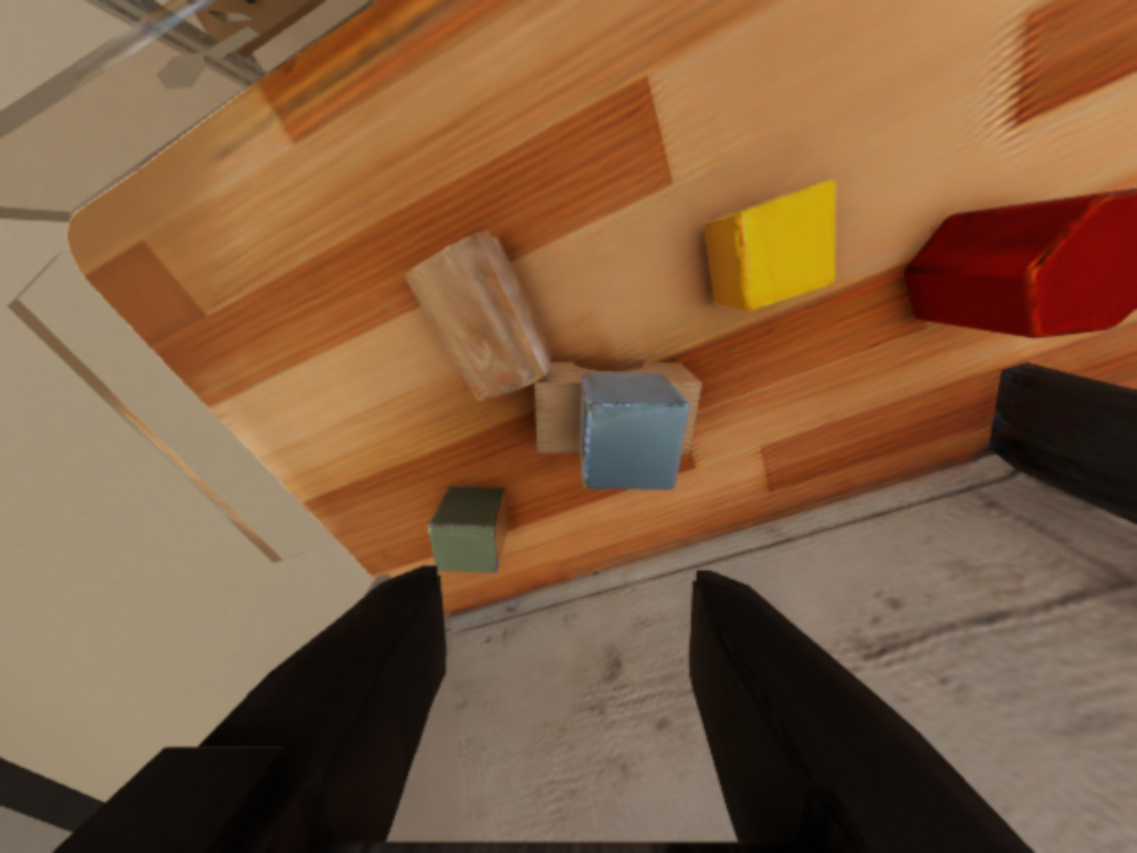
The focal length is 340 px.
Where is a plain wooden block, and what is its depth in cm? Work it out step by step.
Pixel: (489, 356)
Opposite edges: (440, 339), (525, 296)
Apparent size = sqrt((525 - 440)**2 + (339 - 296)**2) = 95 px
True size ~ 3.6 cm
Depth = focal length * true size / apparent size = 340 * 3.6 / 95 = 12.9 cm
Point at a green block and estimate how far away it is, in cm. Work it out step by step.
Pixel: (475, 539)
Opposite edges: (468, 486), (468, 571)
Apparent size = 571 - 486 = 85 px
True size ~ 4.0 cm
Depth = focal length * true size / apparent size = 340 * 4.0 / 85 = 16.0 cm
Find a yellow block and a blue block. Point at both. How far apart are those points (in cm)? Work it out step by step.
Yellow block: pixel (775, 249), depth ~ 10.3 cm
Blue block: pixel (633, 434), depth ~ 9.8 cm
Offset across the image ~ 7.1 cm
Depth offset = 10.3 - 9.8 = 0.5 cm
Distance = sqrt(offset across the image**2 + depth offset**2) = sqrt(7.1**2 + 0.5**2) = 7.1 cm
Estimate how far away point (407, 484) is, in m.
0.177
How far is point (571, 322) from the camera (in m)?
0.141
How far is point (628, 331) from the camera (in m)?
0.143
